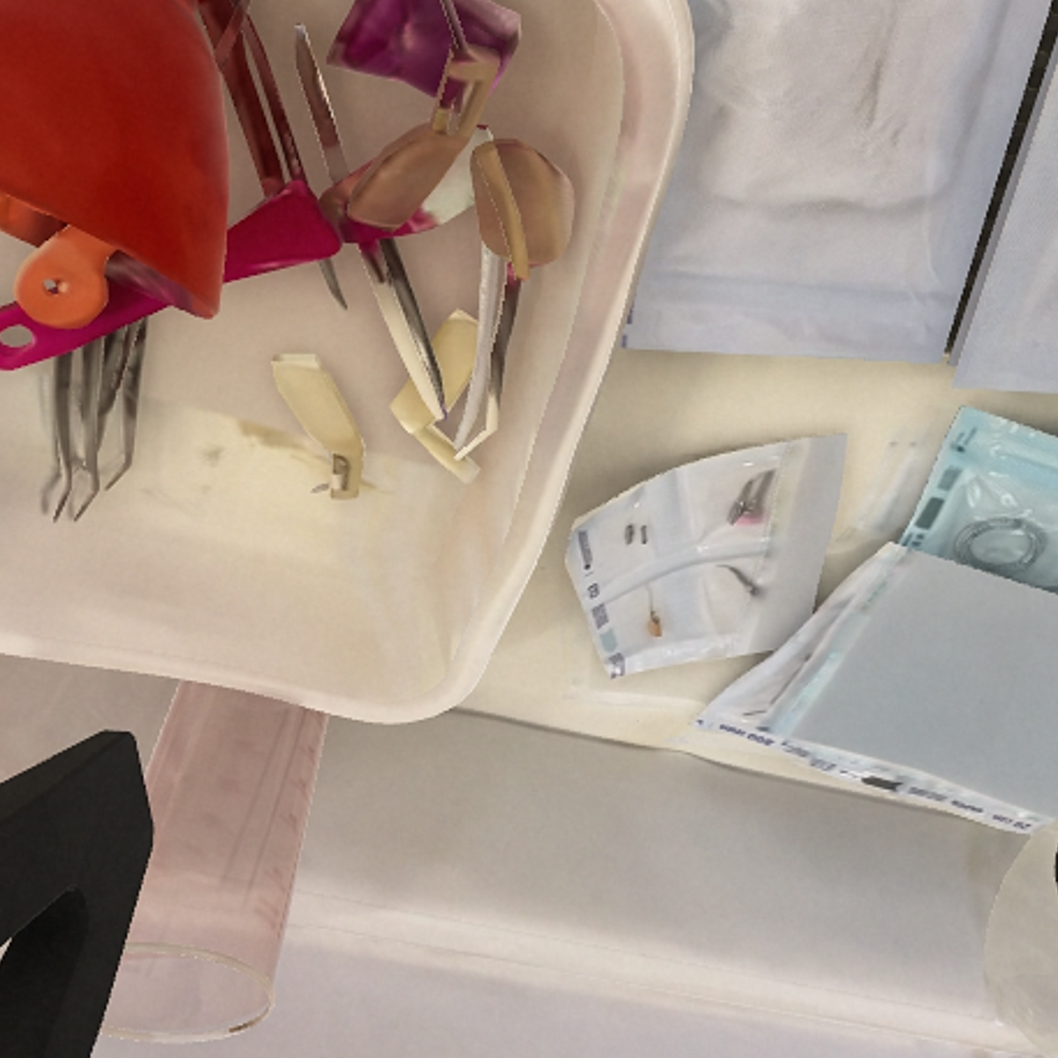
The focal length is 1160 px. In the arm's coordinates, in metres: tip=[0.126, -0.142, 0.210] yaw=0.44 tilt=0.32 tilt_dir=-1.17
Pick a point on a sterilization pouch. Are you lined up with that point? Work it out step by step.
Sterilization pouch: at (843, 700)
Where the gripper would land: (632, 11)
Offset right in the picture ≈ 0.101 m
Offset up in the picture ≈ -0.317 m
Picture right, in the arm's axes = (cos(yaw), sin(yaw)) = (cos(0.44), sin(0.44)) = (0.905, 0.426)
Picture up, in the arm's axes = (-sin(yaw), cos(yaw)) = (-0.426, 0.905)
Move = offset right × picture right + offset up × picture up = 0.101 × (0.905, 0.426) + (-0.317) × (-0.426, 0.905) = (0.226, -0.244) m
New position = tip + move = (0.126, -0.142) + (0.226, -0.244) = (0.352, -0.386) m
Length of the move = √(0.226² + (-0.244)²) = 0.333 m
Lined up (within 0.02 m)? 0.333 ≥ 0.02, so no
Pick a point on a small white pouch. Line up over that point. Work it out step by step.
Small white pouch: at (753, 556)
Where the gripper would land: (632, 11)
Offset right in the picture ≈ 0.054 m
Offset up in the picture ≈ -0.238 m
Picture right, in the arm's axes = (cos(yaw), sin(yaw)) = (cos(0.44), sin(0.44)) = (0.905, 0.426)
Picture up, in the arm's axes = (-sin(yaw), cos(yaw)) = (-0.426, 0.905)
Move = offset right × picture right + offset up × picture up = 0.054 × (0.905, 0.426) + (-0.238) × (-0.426, 0.905) = (0.150, -0.192) m
New position = tip + move = (0.126, -0.142) + (0.150, -0.192) = (0.276, -0.334) m
Length of the move = √(0.150² + (-0.192)²) = 0.244 m
Already lined up (within 0.02 m)? 0.244 ≥ 0.02, so no
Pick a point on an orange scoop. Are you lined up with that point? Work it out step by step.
Orange scoop: at (72, 274)
Where the gripper would land: (632, 11)
Offset right in the picture ≈ -0.154 m
Offset up in the picture ≈ -0.090 m
Picture right, in the arm's axes = (cos(yaw), sin(yaw)) = (cos(0.44), sin(0.44)) = (0.905, 0.426)
Picture up, in the arm's axes = (-sin(yaw), cos(yaw)) = (-0.426, 0.905)
Move = offset right × picture right + offset up × picture up = -0.154 × (0.905, 0.426) + (-0.090) × (-0.426, 0.905) = (-0.101, -0.147) m
New position = tip + move = (0.126, -0.142) + (-0.101, -0.147) = (0.025, -0.289) m
Length of the move = √((-0.101)² + (-0.147)²) = 0.178 m
Lined up (within 0.02 m)? 0.178 ≥ 0.02, so no
